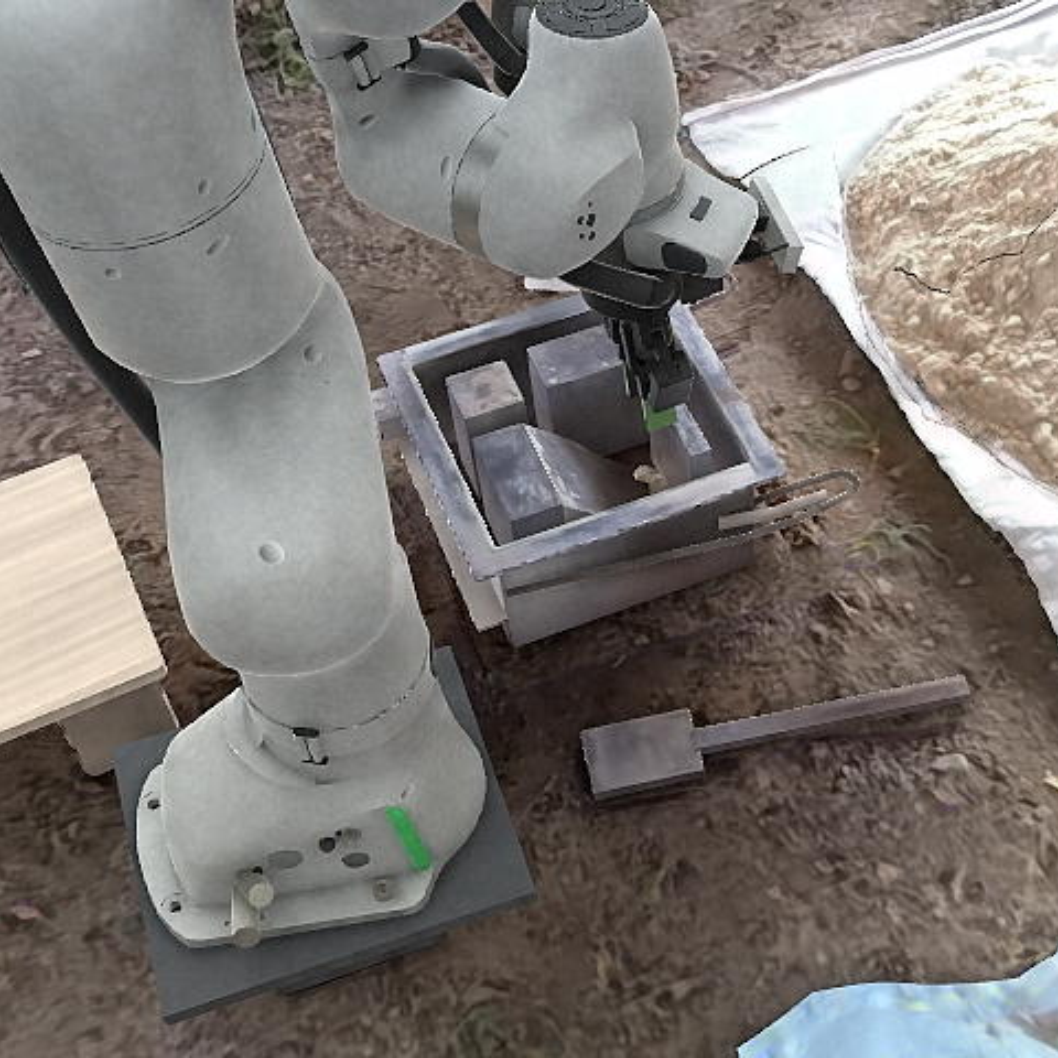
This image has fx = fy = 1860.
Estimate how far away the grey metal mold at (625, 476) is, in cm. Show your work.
Physical size ≈ 25.4 cm
Edge pixels: (562, 297), (667, 592)
Size in the image = √((667 - 562)² + (592 - 297)²) = 313 px
Depth = focal length × physical size / size in the image = 1860 × 25.4 / 313 = 150.9 cm
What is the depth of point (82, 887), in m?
1.31
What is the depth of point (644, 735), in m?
1.36
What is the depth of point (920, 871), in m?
1.30
